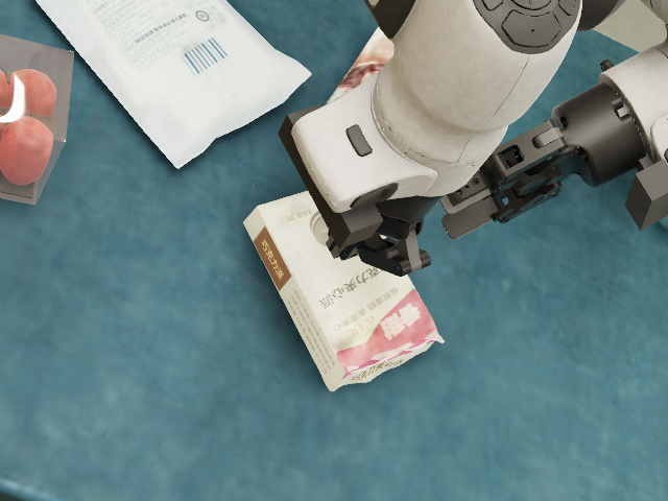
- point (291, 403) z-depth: 41.2 inches
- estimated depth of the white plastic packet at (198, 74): 44.3 inches
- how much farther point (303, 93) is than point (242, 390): 6.7 inches
